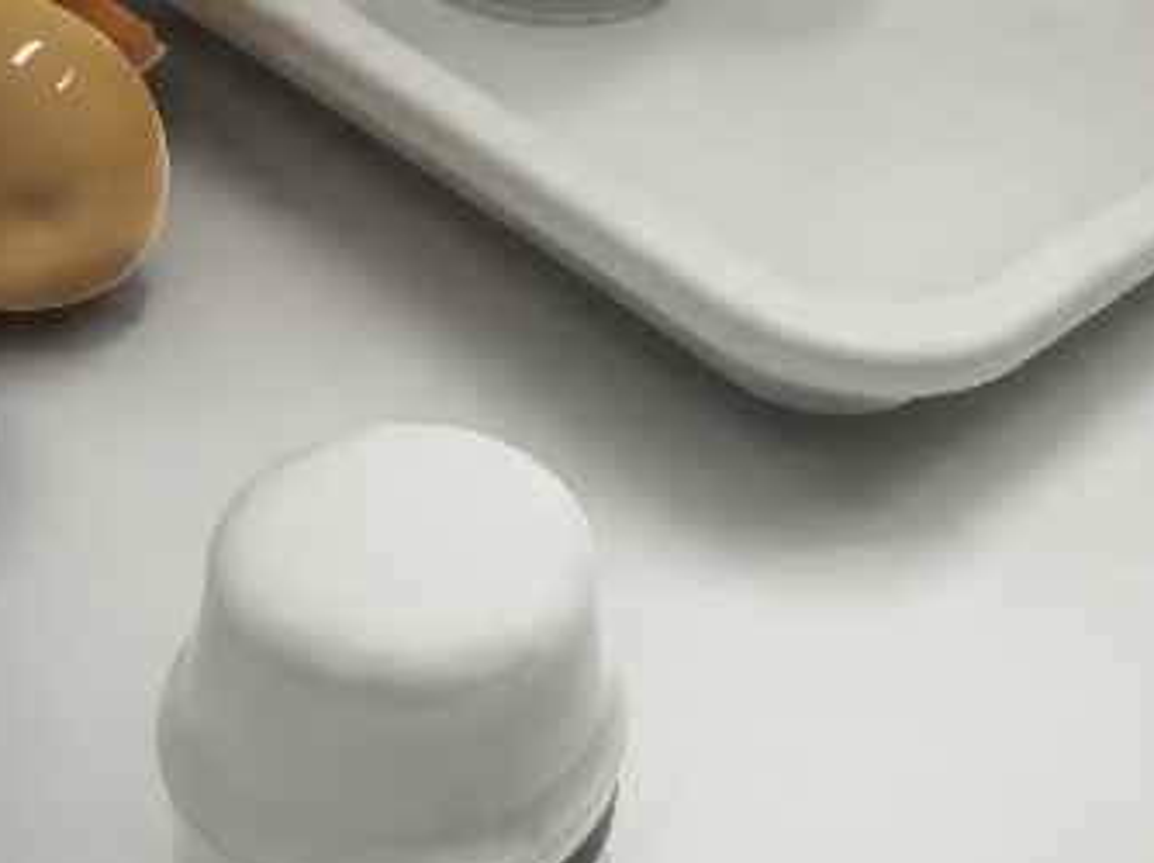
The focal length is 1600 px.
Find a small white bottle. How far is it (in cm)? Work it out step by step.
Pixel: (468, 750)
Opposite edges: (158, 709), (627, 709)
Size in pixels = 627 - 158 = 469 px
True size ≈ 3.8 cm
Distance = focal length * true size / size in pixels = 1600 * 3.8 / 469 = 13.0 cm
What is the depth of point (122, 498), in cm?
21.9
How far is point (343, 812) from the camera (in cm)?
11.9
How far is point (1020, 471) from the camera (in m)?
0.254
